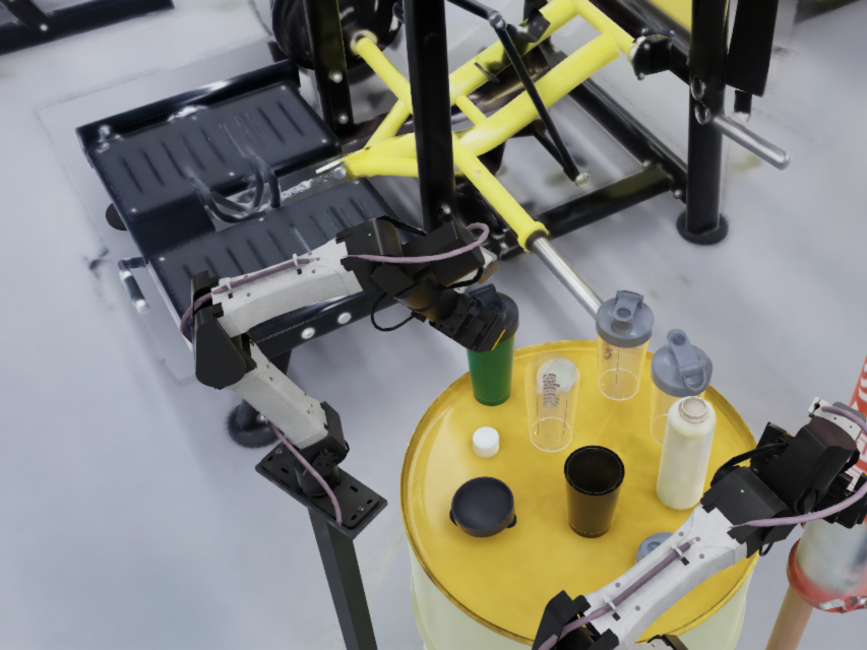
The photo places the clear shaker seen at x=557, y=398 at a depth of 1.65 metres.
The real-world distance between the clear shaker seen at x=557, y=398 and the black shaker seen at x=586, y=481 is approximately 0.14 metres.
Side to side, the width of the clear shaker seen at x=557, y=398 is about 0.08 metres.
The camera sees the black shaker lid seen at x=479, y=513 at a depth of 1.66 metres.
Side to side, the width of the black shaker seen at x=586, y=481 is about 0.08 metres.
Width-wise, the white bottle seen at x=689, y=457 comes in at 0.07 metres.
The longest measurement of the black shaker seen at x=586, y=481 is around 0.15 metres.
